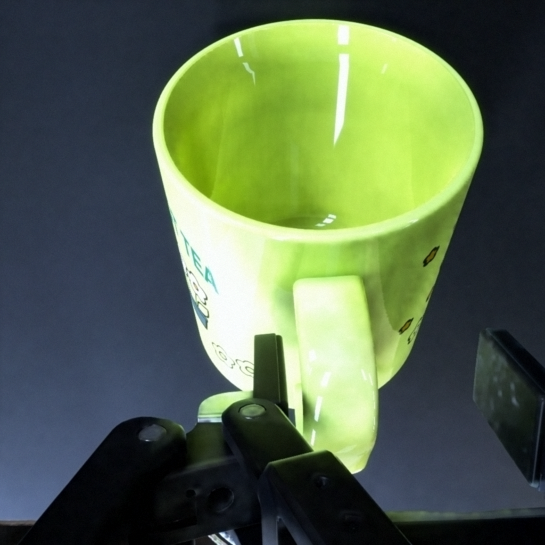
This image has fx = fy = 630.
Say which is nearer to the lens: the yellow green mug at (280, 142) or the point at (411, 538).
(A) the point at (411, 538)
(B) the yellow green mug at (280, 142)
(A) the point at (411, 538)
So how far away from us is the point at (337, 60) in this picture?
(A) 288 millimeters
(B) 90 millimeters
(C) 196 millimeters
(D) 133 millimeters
(C) 196 millimeters
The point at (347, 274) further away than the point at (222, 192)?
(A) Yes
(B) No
(B) No
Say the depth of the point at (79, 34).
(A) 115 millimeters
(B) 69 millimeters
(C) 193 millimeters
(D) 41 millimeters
(C) 193 millimeters
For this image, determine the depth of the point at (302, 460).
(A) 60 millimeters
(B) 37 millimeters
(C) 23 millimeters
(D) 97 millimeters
(D) 97 millimeters
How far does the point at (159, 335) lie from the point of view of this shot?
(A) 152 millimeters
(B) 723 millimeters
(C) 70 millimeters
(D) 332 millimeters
(D) 332 millimeters
